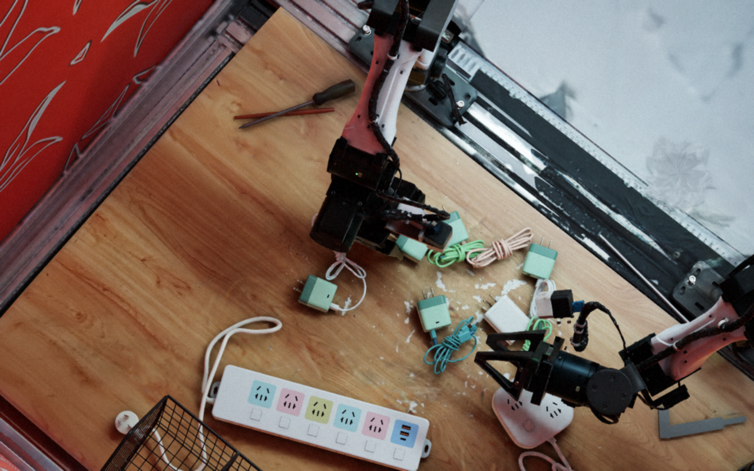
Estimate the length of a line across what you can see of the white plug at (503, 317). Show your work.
Actual size ≈ 4.8 cm
Opposite edges: (495, 329), (514, 303)
Size in pixels = √((514 - 495)² + (329 - 303)²) = 32 px
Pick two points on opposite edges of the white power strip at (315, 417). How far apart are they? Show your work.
Actual size ≈ 32.3 cm
Opposite edges: (211, 388), (430, 449)
Size in pixels = √((430 - 211)² + (449 - 388)²) = 227 px
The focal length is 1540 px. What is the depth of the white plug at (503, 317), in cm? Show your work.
Depth = focal length · actual size / size in pixels = 1540 · 4.8 / 32 = 231.0 cm
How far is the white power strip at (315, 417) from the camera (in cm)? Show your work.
Depth = focal length · actual size / size in pixels = 1540 · 32.3 / 227 = 219.1 cm
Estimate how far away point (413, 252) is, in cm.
223.7
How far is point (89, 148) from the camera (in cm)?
232.8
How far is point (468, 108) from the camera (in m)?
2.317
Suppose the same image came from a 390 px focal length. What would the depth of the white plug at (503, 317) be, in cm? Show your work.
Depth = focal length · actual size / size in pixels = 390 · 4.8 / 32 = 58.5 cm
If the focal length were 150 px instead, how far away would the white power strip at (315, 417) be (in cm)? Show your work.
Depth = focal length · actual size / size in pixels = 150 · 32.3 / 227 = 21.3 cm
